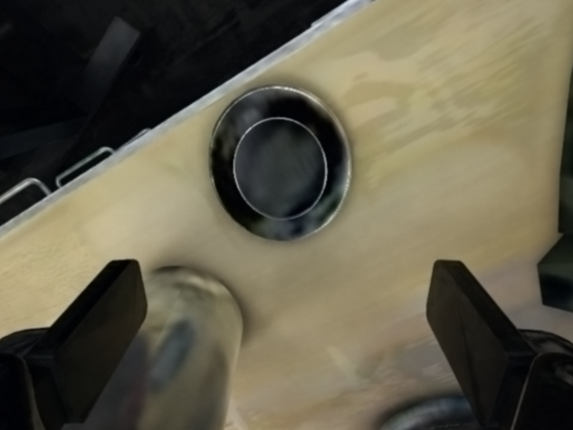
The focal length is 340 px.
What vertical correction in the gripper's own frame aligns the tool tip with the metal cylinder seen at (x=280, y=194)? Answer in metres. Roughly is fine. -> 0.01 m down
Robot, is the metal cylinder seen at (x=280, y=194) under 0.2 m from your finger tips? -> Yes
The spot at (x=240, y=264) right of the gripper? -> No
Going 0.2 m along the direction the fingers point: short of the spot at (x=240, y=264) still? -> No
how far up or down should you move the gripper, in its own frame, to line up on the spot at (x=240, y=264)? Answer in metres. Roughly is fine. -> 0.06 m down
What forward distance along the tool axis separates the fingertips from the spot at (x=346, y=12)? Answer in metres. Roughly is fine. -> 0.15 m
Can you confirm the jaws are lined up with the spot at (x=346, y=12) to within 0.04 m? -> No
